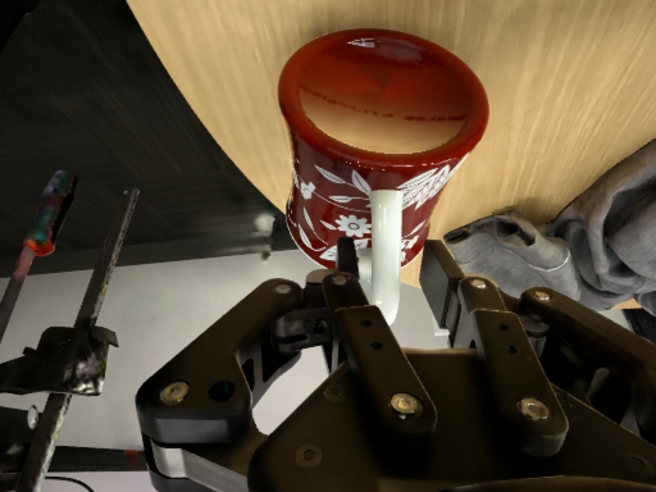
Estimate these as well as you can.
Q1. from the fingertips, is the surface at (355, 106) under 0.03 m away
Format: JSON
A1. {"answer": false}

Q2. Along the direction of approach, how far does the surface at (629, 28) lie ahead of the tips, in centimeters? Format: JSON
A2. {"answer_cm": 6.4}

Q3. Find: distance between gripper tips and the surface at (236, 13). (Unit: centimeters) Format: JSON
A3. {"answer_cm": 13.7}

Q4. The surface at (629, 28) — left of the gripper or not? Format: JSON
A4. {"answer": false}

